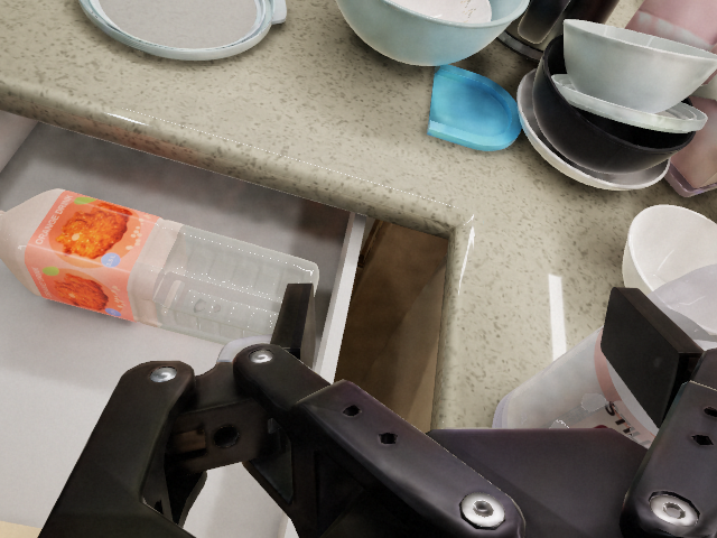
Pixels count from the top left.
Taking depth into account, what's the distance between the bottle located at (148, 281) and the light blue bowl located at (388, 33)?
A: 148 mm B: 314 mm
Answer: B
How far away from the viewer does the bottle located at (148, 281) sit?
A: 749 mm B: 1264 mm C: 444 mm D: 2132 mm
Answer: C
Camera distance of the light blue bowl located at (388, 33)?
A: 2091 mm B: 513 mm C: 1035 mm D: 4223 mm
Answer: B
